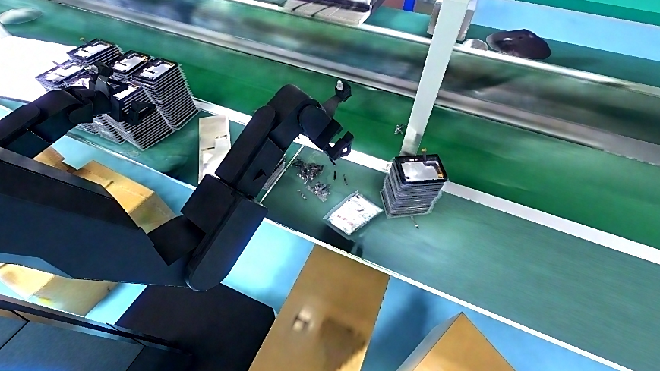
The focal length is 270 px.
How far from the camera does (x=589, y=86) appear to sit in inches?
47.84

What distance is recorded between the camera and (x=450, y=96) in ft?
3.777

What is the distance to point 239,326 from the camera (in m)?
1.080

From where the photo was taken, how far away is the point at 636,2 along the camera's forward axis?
44.6 cm

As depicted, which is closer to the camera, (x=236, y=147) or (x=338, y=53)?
(x=236, y=147)

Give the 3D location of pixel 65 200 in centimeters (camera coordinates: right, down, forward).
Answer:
(-25.9, 1.5, 27.5)

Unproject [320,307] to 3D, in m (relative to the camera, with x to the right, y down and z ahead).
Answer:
(-0.030, 0.460, 0.994)

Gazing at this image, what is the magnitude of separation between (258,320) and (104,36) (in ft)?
5.359

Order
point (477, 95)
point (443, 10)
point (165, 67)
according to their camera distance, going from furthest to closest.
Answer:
point (477, 95) > point (165, 67) > point (443, 10)

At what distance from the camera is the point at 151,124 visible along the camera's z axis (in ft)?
3.084

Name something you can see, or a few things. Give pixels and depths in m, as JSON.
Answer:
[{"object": "upright post", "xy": [434, 63], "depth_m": 0.579}, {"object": "white plastic bag", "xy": [358, 206], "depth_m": 0.791}]

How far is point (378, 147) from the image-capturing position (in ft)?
3.178

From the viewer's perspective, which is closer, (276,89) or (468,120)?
(468,120)

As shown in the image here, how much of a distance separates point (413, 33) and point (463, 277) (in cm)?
138.7

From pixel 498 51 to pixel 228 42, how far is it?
1419mm

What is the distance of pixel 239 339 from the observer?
105.2cm

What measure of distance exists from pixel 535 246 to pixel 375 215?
1.498 feet

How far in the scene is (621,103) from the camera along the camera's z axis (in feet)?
3.718
